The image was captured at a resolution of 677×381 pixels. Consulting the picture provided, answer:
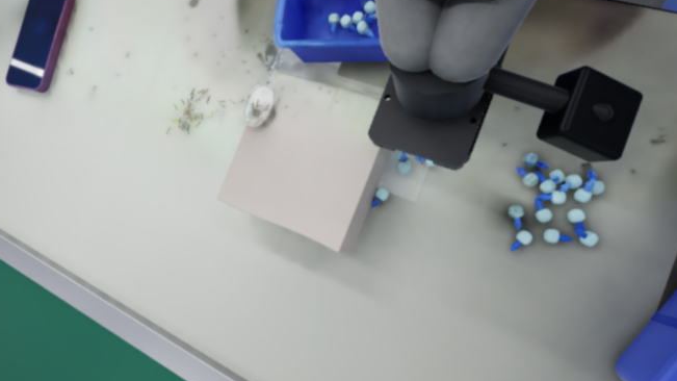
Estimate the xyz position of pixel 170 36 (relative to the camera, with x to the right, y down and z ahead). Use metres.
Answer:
(-0.230, -0.209, 0.513)

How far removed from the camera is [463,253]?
1.264 feet

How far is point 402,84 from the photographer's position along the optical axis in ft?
0.694

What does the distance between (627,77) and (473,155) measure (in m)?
0.153

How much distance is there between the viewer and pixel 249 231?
44.7 cm

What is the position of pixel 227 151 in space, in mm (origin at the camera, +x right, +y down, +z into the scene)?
(-138, -48, 468)

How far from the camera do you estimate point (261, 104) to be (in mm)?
395

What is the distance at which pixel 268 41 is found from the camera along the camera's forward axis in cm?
47.3

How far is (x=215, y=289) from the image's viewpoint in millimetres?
448

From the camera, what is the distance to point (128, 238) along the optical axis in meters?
0.488

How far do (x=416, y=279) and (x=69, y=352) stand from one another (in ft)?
1.525

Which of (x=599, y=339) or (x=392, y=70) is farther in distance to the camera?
(x=599, y=339)

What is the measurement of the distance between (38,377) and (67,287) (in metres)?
0.134

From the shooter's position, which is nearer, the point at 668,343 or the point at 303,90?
the point at 668,343

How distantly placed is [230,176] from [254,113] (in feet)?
0.229

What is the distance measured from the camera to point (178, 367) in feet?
1.423

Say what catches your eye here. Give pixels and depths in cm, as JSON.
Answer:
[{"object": "oval dish", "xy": [265, 98], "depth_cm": 39.5}, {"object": "phone", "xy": [47, 19], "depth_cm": 55.9}, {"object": "pale pinkish-beige box", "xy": [315, 182], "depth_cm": 37.2}]

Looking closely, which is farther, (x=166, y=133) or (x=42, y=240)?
(x=42, y=240)
